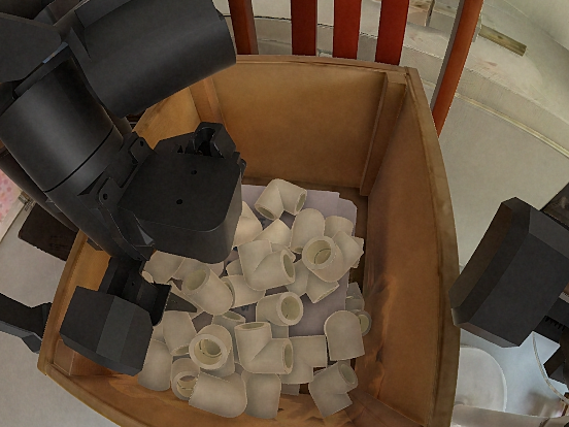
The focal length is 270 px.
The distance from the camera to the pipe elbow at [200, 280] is 9.6 inches.
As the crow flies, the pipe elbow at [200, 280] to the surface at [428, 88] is 18.6 inches.
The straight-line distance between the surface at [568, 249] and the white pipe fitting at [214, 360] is 9.7 inches.
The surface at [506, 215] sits 3.3 inches from the camera.
